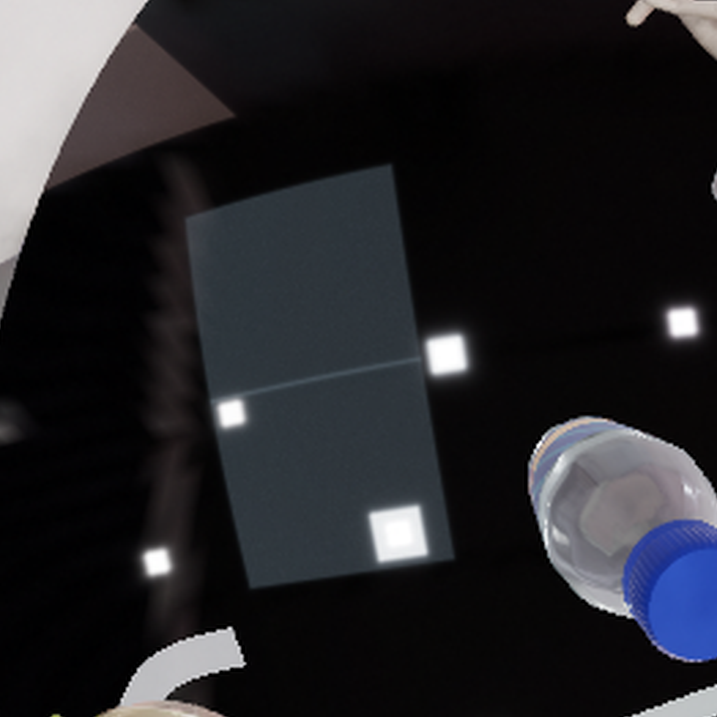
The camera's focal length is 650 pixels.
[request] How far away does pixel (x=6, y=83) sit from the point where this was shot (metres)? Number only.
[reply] 0.907
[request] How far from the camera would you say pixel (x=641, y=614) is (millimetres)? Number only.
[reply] 126
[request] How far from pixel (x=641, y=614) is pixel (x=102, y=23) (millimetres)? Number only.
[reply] 1052
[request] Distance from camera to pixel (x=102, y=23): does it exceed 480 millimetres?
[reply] Yes.
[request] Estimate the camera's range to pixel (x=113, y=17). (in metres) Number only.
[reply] 0.869
